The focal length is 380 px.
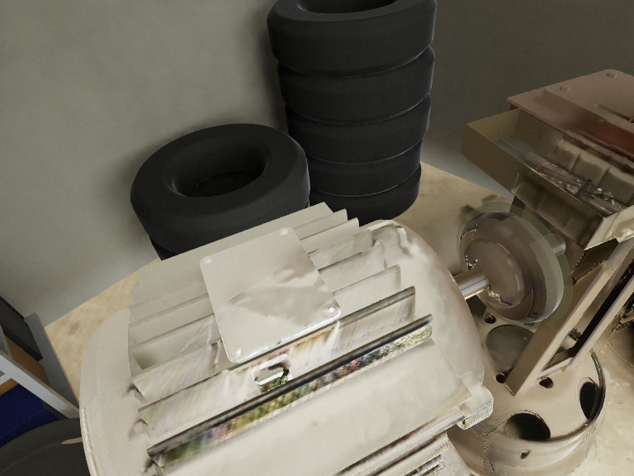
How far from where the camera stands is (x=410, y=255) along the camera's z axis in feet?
0.761

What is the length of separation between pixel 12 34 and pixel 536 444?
210.9 centimetres

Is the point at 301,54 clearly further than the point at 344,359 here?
Yes

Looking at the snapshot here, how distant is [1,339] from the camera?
46.52 inches

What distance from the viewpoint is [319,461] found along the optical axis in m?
0.169

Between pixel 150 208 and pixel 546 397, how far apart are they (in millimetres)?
1449

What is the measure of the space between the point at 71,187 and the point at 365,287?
1.834 m

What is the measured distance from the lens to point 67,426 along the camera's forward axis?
3.987 ft

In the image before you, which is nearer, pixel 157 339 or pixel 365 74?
pixel 157 339

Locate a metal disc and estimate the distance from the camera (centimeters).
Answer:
(489, 256), 28.9 centimeters

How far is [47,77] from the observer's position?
1.425 meters

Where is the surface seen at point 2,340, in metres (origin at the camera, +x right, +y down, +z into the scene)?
(-0.970, 0.316, 1.177)

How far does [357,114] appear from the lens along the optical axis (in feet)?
5.396

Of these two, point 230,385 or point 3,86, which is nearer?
point 230,385

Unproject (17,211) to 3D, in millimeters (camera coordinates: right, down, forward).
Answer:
(-1221, -109, 1559)

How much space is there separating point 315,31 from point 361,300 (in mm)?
1506

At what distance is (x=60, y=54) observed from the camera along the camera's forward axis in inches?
55.91

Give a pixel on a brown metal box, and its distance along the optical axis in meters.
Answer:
(608, 95), 0.733 meters

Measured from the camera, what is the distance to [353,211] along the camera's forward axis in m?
2.032
